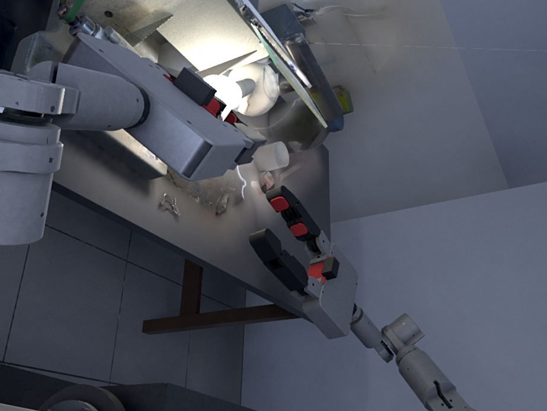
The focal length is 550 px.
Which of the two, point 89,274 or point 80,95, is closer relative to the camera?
point 80,95

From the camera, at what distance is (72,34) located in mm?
782

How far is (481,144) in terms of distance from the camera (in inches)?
75.81

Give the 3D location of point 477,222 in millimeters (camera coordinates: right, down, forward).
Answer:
(821, 67, 2227)

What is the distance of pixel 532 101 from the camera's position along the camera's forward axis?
5.567ft

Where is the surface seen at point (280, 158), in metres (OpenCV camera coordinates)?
(0.019, -0.121, 1.437)

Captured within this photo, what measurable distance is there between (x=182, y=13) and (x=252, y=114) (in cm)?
25.5

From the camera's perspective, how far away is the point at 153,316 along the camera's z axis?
204.1 centimetres

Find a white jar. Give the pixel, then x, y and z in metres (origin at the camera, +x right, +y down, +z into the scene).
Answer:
(274, 159), at (0.002, -0.119, 1.435)

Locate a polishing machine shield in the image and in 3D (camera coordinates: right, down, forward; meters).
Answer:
(270,46), at (-0.004, -0.229, 0.801)

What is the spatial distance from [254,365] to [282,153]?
4.372 ft

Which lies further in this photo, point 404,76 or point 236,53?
point 404,76

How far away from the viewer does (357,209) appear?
7.954 feet

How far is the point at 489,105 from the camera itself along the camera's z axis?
1.721m

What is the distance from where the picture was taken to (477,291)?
2120mm

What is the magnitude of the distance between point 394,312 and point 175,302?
883mm

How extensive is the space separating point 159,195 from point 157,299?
1086 mm

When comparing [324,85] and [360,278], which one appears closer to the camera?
[324,85]

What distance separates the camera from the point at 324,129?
60.90 inches
